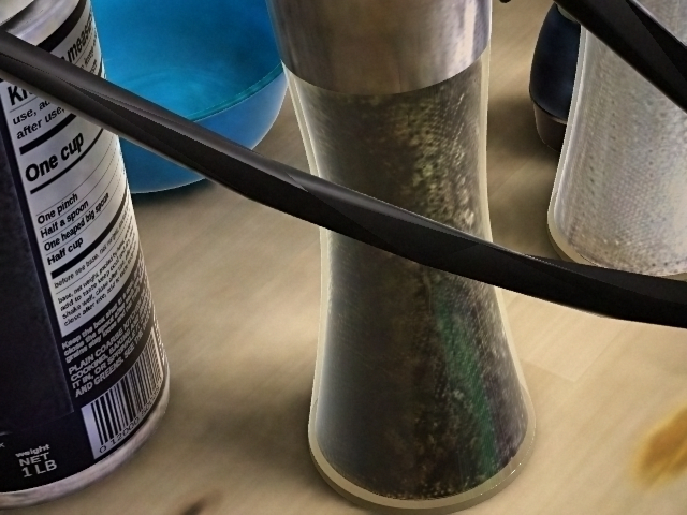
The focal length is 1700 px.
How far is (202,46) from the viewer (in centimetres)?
61.5

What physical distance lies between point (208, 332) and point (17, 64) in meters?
0.361

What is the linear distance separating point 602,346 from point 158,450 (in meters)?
0.130

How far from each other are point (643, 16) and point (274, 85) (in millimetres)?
424

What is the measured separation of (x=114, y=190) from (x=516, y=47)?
0.224m

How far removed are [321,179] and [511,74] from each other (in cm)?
44.8

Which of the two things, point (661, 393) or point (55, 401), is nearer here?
point (55, 401)

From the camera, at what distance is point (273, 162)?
0.159 m

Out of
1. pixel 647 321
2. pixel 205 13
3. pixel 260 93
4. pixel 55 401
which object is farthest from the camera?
pixel 205 13

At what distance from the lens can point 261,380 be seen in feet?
1.614

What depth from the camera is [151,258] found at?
539 millimetres

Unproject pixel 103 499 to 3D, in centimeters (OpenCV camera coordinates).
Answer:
(-6.5, 6.6, 46.2)

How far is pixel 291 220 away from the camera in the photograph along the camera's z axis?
0.548 metres

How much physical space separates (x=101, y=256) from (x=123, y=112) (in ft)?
0.923

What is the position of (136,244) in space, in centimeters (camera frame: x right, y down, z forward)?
(-5.5, -0.4, 45.6)

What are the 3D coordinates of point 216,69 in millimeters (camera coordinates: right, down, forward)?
(-45, -67, 609)

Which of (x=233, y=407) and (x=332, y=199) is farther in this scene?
(x=233, y=407)

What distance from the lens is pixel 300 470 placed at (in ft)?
1.521

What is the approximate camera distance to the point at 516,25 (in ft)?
2.047

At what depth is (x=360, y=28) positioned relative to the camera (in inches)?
14.02

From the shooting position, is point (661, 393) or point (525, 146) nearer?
point (661, 393)

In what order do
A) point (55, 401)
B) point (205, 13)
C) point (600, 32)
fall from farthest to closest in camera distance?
point (205, 13) → point (55, 401) → point (600, 32)

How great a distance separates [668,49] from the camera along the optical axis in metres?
0.126
